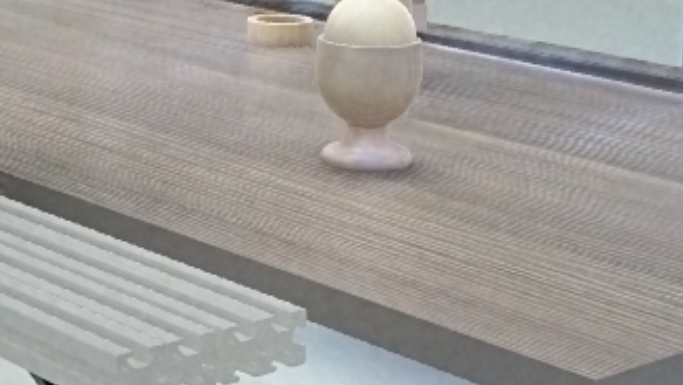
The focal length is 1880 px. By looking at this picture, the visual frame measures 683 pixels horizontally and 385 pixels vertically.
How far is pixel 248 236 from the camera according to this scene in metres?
0.747

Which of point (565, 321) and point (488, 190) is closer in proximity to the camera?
point (565, 321)

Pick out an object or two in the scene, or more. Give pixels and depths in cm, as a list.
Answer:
- wooden ring (271, 30): 116.7 cm
- wooden egg cup (350, 88): 84.3 cm
- wooden ball (359, 15): 84.1 cm

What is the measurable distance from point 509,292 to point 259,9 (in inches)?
26.37

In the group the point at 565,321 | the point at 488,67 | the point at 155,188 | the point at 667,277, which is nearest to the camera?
the point at 565,321

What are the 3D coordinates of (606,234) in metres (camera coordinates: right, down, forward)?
(0.108, 0.017, 0.765)

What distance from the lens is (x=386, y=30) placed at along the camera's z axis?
0.840m

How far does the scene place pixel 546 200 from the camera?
0.815 m

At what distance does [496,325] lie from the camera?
2.117ft

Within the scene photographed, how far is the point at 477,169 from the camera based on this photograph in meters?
0.868

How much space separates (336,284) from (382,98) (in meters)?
0.176

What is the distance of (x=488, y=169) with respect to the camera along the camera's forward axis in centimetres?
86.9

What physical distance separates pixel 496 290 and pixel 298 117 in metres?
0.304

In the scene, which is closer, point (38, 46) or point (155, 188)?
point (155, 188)

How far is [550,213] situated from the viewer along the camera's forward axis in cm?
79.5

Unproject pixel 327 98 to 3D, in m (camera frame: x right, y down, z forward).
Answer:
(-0.006, -0.043, 0.855)

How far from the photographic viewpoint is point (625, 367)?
0.607 metres

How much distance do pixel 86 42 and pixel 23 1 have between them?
178 mm
